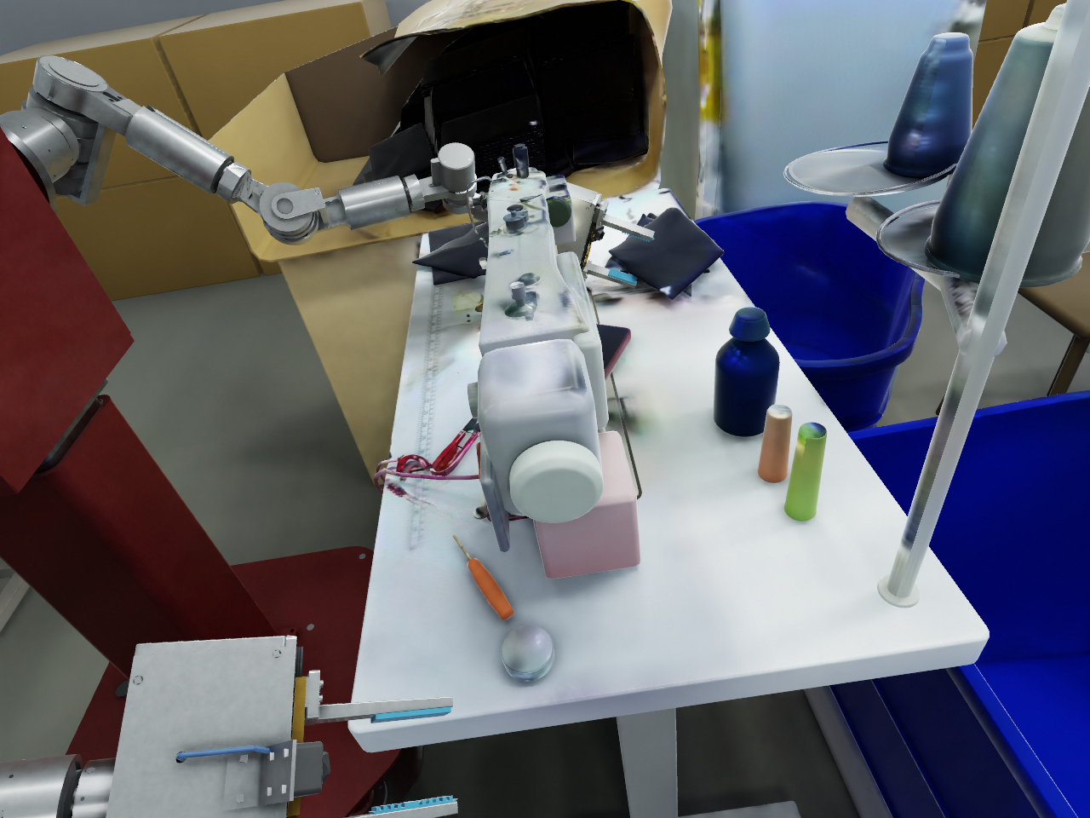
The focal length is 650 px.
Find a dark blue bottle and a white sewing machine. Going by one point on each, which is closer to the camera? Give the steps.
Dark blue bottle: pixel (745, 382), depth ≈ 68.9 cm
White sewing machine: pixel (531, 338), depth ≈ 56.7 cm
Comparison: 56.7 < 68.9
Closer to the camera: white sewing machine
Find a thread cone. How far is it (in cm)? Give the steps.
Position in the image: (940, 126)
Edges: (905, 94), (971, 120)
Size in pixels = √((971 - 905)² + (120 - 94)²) = 71 px
Physical size ≈ 5.3 cm
Depth = focal length · physical size / size in pixels = 650 · 5.3 / 71 = 48.5 cm
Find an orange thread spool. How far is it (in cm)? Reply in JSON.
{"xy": [776, 455], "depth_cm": 65.9}
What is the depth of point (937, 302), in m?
2.138
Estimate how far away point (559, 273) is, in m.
0.653
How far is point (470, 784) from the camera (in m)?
1.175
